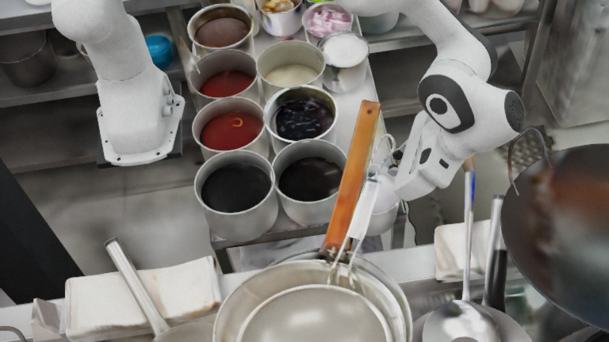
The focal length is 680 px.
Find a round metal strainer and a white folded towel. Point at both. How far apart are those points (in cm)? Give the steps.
Round metal strainer: pixel (282, 321), depth ≈ 115.7 cm
White folded towel: pixel (94, 294), depth ≈ 127.6 cm
Difference in the image plane ≈ 35.7 cm
Depth difference = 127.6 - 115.7 = 11.9 cm
Distance = sqrt(difference in the image plane^2 + depth difference^2) = sqrt(35.7^2 + 11.9^2) = 37.6 cm
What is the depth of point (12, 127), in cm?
235.7
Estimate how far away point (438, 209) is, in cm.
229.1
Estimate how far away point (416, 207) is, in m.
2.302
